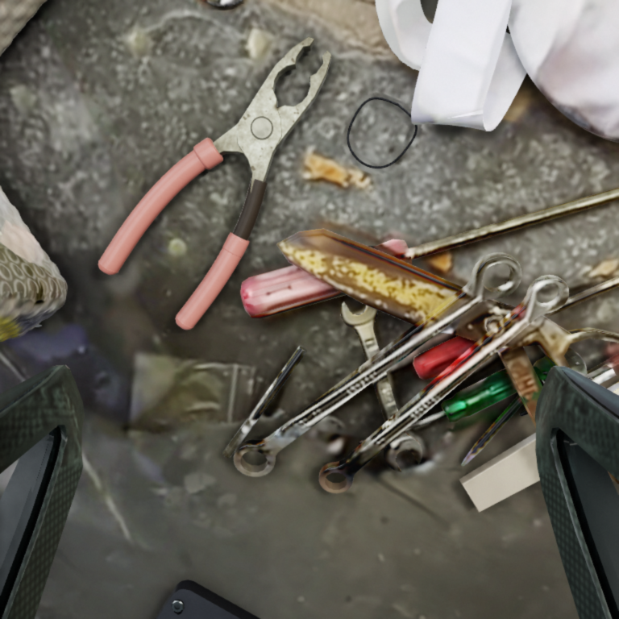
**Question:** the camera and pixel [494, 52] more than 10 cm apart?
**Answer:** Yes.

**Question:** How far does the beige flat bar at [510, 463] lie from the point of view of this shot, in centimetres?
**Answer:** Roughly 34.9 cm from the viewpoint.

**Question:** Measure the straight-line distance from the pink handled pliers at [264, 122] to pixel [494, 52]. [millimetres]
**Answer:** About 136 mm apart.

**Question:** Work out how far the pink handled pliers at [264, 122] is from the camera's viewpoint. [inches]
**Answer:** Around 12.3 in.

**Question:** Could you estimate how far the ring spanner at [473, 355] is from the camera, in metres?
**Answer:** Looks like 0.306 m.

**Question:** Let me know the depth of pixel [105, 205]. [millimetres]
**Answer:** Roughly 332 mm from the viewpoint.

